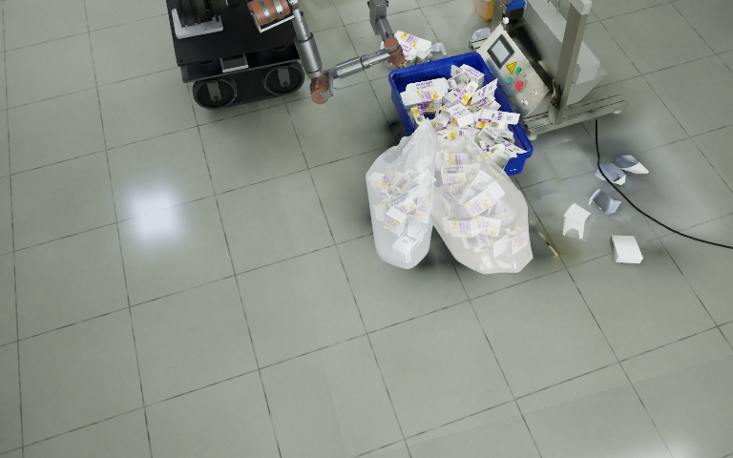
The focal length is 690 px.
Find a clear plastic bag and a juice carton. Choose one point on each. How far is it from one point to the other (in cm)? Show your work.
Clear plastic bag: at (409, 171), depth ≈ 250.7 cm
Juice carton: at (464, 114), depth ≈ 280.2 cm
Offset in the image plane ≈ 34.9 cm
Depth offset = 280.2 - 250.7 = 29.5 cm
Total distance = √(offset in the image plane² + depth offset²) = √(34.9² + 29.5²) = 45.7 cm
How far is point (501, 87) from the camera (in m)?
3.038
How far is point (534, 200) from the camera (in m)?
2.773
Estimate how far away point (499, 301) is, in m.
2.526
